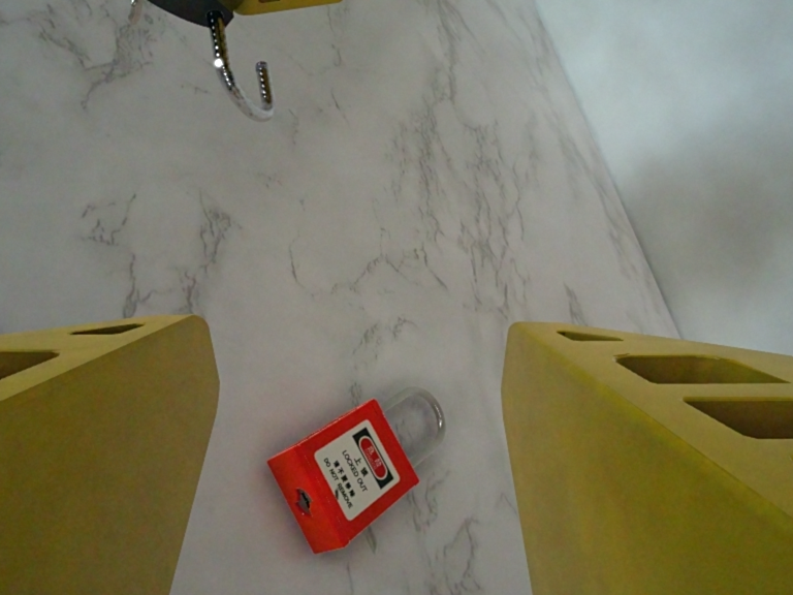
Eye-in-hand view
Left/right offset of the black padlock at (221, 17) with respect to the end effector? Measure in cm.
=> Left: 5.0 cm
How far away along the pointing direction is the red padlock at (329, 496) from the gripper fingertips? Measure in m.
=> 0.070 m
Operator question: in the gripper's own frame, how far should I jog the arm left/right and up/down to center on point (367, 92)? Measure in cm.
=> Left: 1.4 cm, down: 1.8 cm
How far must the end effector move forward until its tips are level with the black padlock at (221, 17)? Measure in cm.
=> 12.9 cm
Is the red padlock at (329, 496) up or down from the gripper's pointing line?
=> Down
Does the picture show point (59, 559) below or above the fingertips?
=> Below
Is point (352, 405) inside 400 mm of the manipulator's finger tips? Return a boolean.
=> True
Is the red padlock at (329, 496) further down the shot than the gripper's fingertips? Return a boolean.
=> True
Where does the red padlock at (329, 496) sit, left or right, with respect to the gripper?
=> Left
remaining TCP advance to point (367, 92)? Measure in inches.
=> 12.3 in
